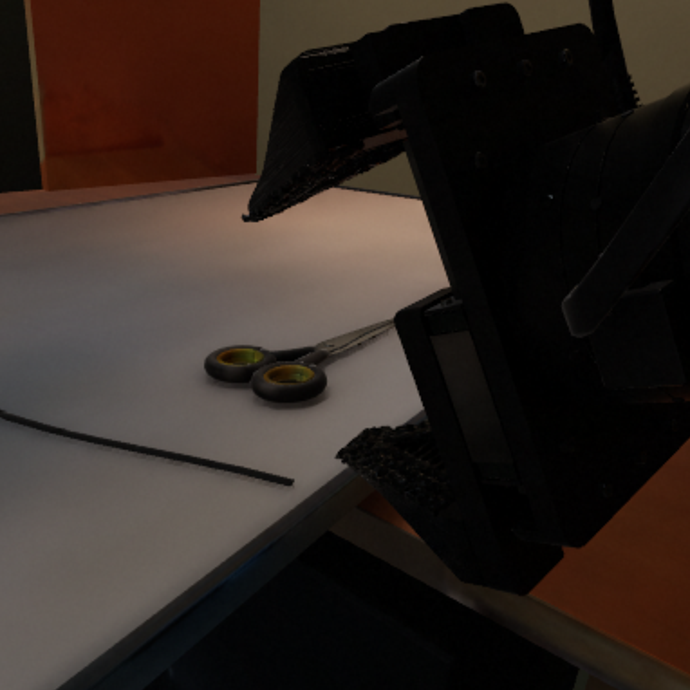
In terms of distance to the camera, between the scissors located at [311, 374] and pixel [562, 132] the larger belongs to the scissors located at [311, 374].
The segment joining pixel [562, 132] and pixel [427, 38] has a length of 37 millimetres.
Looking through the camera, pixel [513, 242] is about 134 millimetres away.
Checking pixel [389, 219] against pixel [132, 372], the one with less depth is pixel [132, 372].
